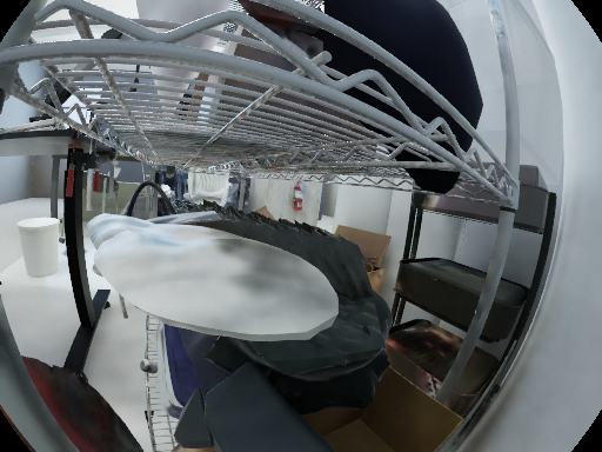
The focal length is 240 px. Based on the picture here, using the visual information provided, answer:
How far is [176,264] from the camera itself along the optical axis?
80mm

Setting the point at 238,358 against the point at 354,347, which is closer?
the point at 354,347

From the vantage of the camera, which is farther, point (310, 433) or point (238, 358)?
point (238, 358)

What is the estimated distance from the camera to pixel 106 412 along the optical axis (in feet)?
0.706

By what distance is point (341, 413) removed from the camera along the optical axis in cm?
40.9

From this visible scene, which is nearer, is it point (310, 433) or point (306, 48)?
point (310, 433)

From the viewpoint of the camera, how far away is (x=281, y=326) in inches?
2.52

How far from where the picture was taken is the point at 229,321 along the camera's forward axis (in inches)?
2.44

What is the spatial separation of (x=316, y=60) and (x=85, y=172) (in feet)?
7.741

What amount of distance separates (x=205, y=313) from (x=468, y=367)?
34.45 inches

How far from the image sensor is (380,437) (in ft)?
1.280

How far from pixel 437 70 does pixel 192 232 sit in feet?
0.976

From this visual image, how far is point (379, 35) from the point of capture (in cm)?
18.5

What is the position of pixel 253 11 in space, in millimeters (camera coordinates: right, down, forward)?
(-70, -316, 254)

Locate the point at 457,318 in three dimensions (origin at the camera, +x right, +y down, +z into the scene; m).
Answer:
(0.405, 0.238, 0.503)

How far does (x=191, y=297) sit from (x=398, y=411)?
0.526 meters

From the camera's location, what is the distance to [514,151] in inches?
9.96
